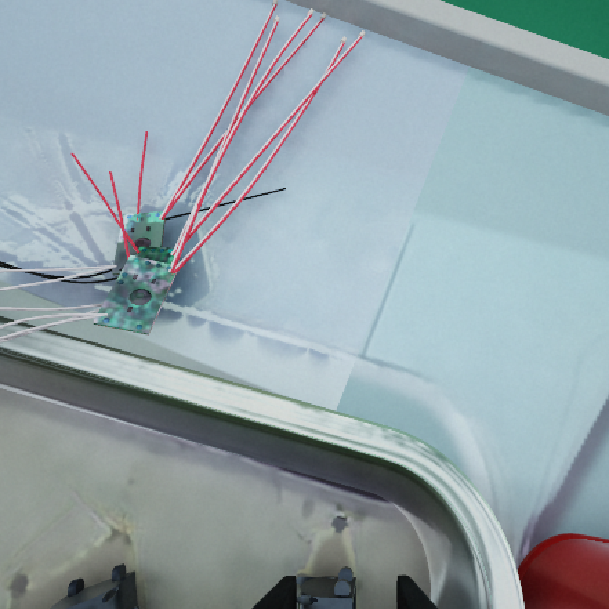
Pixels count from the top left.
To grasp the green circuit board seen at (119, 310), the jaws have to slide left.
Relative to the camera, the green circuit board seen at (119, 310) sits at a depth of 4.3 inches.
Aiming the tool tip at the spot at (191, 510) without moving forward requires 1.8 inches to the left and 0.5 inches up.
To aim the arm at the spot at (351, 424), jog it 0.0 inches to the right and 1.5 inches up.
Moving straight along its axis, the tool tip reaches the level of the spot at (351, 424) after 0.5 inches.
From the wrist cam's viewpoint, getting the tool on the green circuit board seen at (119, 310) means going up.
